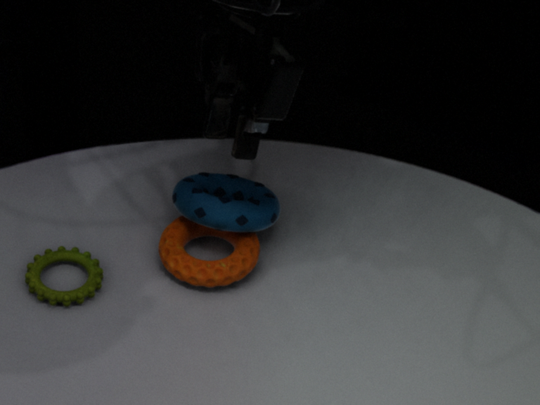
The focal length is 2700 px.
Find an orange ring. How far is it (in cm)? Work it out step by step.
Location: (228, 270)
Opposite edges: (158, 244), (255, 265)
Apparent size = √((255 - 158)² + (265 - 244)²) = 99 px
Actual size ≈ 8.7 cm
Depth = focal length · actual size / apparent size = 2700 · 8.7 / 99 = 237.3 cm
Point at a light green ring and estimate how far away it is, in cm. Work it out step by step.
Location: (55, 295)
Opposite edges: (25, 274), (102, 278)
Apparent size = √((102 - 25)² + (278 - 274)²) = 77 px
Actual size ≈ 6.7 cm
Depth = focal length · actual size / apparent size = 2700 · 6.7 / 77 = 234.9 cm
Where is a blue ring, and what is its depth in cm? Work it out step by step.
Location: (202, 193)
Opposite edges: (172, 198), (280, 207)
Apparent size = √((280 - 172)² + (207 - 198)²) = 108 px
Actual size ≈ 9.6 cm
Depth = focal length · actual size / apparent size = 2700 · 9.6 / 108 = 240.0 cm
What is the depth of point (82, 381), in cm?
226.8
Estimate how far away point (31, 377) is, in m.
2.271
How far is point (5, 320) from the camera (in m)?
2.322
